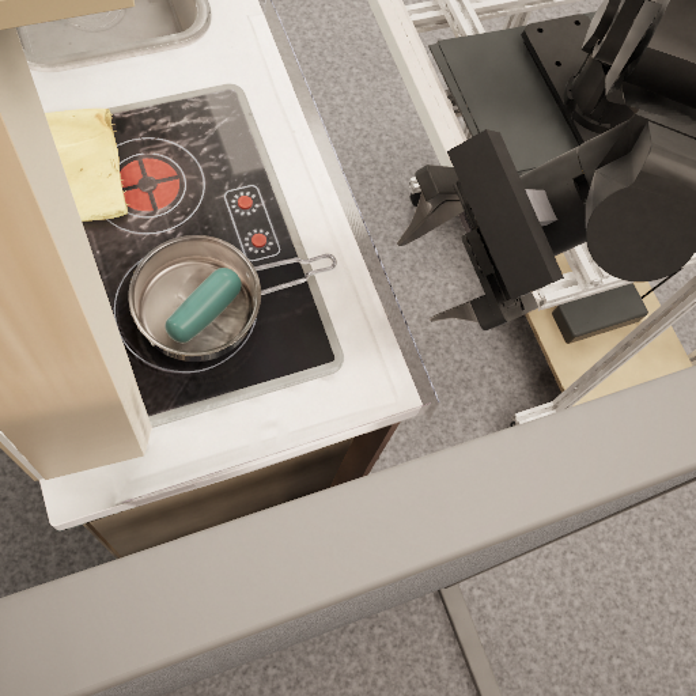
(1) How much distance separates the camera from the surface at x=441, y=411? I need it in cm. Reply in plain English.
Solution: Looks like 130.8 centimetres.
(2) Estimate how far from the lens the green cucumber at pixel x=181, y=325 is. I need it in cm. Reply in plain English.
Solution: It's 58.8 centimetres away.
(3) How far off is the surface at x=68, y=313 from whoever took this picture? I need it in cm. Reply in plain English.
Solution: The depth is 34.8 centimetres.
